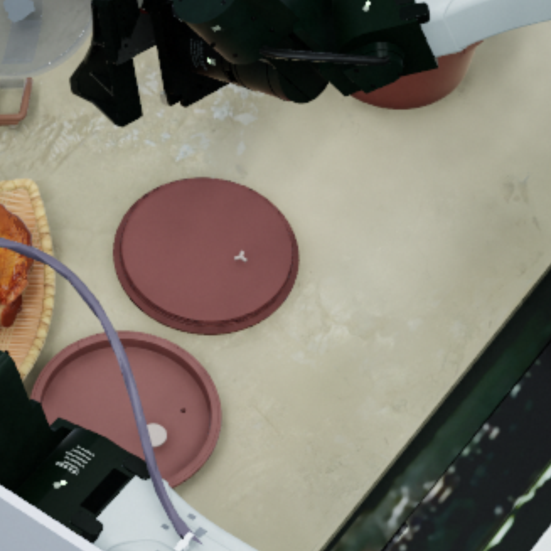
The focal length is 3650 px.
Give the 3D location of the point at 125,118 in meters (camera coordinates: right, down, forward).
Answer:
(-0.107, -0.112, 2.608)

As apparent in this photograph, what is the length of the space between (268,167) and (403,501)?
309 millimetres

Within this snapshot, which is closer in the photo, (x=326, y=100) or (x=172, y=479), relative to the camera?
(x=172, y=479)

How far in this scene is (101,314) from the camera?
2264 millimetres

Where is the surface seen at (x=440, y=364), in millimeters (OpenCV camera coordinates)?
(127, 68, 2796)

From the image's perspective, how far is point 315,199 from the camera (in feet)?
9.416

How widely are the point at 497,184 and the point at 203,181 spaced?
0.774 ft

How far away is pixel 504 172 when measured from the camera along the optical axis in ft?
9.513

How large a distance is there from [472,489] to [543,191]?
0.284 metres

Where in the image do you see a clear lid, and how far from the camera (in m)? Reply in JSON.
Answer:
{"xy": [0, 12], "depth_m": 2.913}

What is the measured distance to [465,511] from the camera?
2724 millimetres

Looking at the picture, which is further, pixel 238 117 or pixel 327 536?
pixel 238 117

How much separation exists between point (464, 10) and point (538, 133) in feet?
1.487

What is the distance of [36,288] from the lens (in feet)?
9.117

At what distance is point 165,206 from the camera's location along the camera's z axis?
2840 mm

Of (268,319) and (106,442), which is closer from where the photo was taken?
(106,442)

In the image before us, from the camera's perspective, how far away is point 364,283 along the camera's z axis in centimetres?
283.1

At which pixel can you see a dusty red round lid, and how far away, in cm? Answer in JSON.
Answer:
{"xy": [235, 238], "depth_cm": 282.9}

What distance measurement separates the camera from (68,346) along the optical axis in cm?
276.4
